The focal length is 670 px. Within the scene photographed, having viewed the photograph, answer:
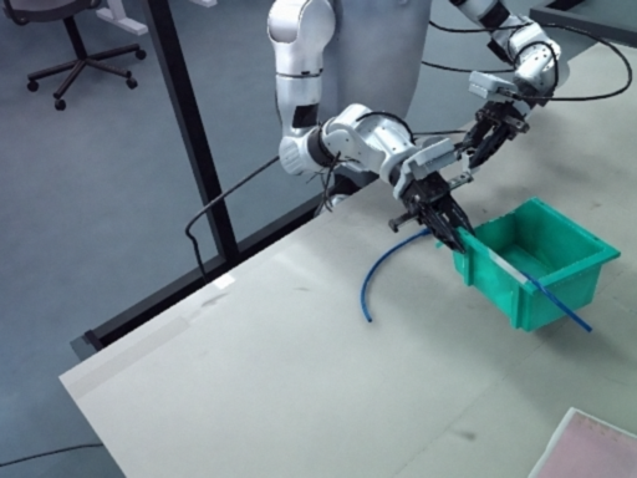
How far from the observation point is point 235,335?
0.867m

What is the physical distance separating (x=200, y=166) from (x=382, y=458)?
4.211 feet

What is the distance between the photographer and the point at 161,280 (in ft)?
7.183

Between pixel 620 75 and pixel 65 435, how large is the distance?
1565 mm

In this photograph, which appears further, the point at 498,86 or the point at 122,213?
the point at 122,213

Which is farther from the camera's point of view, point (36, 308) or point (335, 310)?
point (36, 308)

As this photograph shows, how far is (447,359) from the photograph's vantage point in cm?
78.8

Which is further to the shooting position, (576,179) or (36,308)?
(36,308)

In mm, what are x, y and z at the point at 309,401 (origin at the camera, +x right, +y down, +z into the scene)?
(-11, 187, 769)

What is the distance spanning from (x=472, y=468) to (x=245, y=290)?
0.397 m

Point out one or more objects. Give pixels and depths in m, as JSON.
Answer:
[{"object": "green bin", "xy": [540, 238], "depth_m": 0.828}, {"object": "blue cable", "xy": [371, 271], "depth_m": 0.916}]

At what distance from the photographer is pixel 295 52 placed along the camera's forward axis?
36.69 inches

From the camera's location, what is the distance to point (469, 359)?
2.568 feet

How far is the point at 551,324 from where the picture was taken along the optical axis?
80.6 cm

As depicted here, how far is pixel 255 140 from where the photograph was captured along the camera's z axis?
110.92 inches

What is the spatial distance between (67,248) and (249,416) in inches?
72.61

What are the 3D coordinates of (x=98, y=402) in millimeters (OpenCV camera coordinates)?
(-267, 199, 812)

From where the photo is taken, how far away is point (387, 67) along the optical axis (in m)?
1.046
